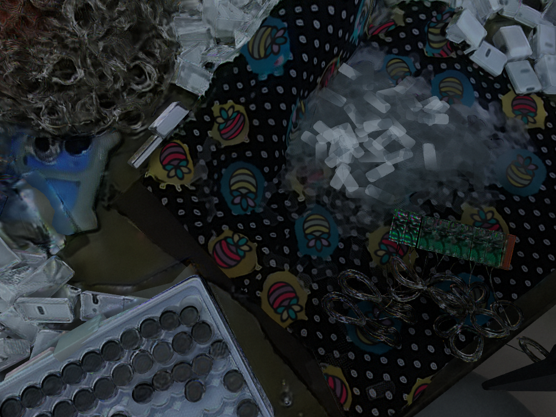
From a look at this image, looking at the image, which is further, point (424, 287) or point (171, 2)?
point (171, 2)

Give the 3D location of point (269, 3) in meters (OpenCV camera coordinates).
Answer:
(-0.006, -0.128, 0.202)

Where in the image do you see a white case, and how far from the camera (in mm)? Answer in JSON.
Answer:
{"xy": [515, 69], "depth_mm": 250}

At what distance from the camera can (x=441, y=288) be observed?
20.5 cm

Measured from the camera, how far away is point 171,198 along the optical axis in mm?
203

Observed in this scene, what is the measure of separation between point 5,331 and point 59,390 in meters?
0.05

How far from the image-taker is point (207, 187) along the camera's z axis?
0.21m

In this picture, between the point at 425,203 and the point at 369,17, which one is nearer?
the point at 425,203

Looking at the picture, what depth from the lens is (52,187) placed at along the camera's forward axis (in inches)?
8.10

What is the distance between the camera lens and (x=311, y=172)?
222 millimetres

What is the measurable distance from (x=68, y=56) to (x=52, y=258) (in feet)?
0.41

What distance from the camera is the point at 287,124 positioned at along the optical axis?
0.21m

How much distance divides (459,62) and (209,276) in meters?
0.24

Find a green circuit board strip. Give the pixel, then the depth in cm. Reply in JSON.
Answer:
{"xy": [450, 242], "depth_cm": 20.6}

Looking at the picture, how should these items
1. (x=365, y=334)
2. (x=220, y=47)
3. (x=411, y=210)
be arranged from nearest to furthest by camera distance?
(x=365, y=334)
(x=411, y=210)
(x=220, y=47)

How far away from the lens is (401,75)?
0.807 ft

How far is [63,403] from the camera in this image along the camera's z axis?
154 mm

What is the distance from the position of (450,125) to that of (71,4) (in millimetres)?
263

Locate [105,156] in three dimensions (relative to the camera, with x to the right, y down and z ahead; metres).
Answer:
(-0.123, -0.036, 0.217)
